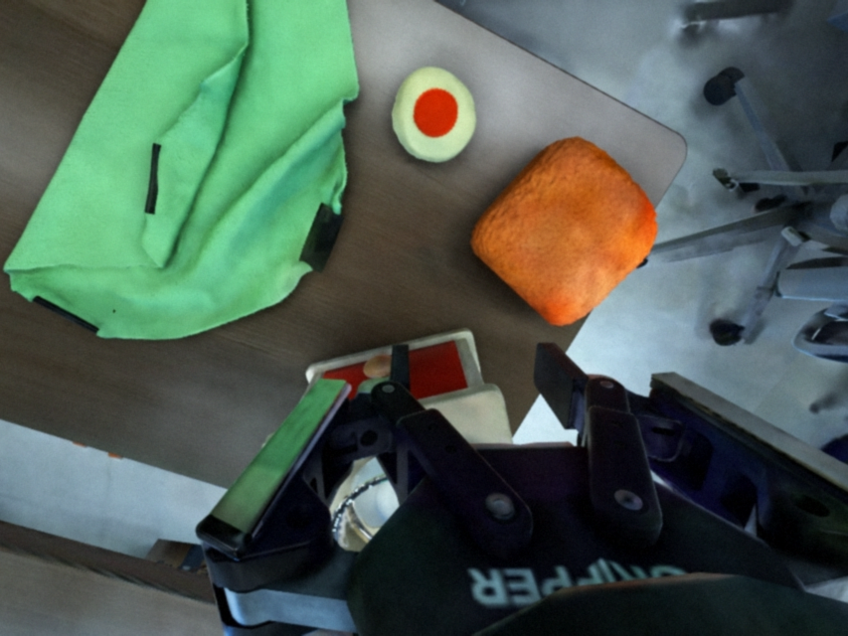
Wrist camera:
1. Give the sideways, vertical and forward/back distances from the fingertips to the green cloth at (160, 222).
20.8 cm left; 5.2 cm up; 12.3 cm forward
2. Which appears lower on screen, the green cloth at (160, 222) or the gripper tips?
the gripper tips
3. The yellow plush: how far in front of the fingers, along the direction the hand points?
10.3 cm
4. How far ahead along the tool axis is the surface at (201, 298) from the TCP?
12.9 cm
